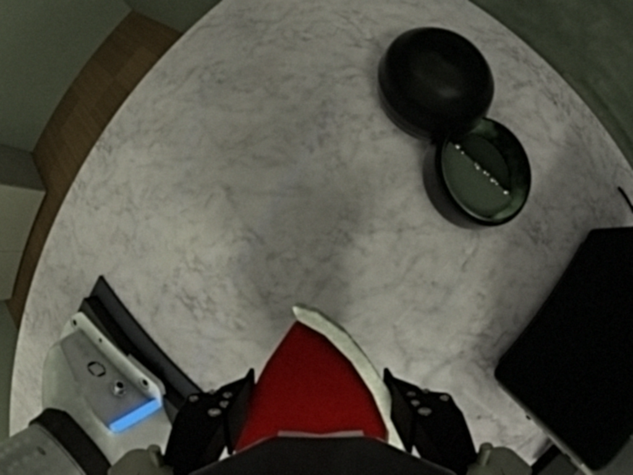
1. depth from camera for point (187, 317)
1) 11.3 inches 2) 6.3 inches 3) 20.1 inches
1) 11.3 inches
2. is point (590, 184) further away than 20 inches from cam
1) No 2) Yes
1) No
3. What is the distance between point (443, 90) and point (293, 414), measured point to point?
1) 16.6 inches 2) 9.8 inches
2) 9.8 inches
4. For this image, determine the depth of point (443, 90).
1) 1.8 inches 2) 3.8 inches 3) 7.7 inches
3) 7.7 inches
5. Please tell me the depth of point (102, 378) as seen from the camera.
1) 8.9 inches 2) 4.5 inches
1) 8.9 inches
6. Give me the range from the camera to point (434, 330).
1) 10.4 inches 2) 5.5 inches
1) 10.4 inches
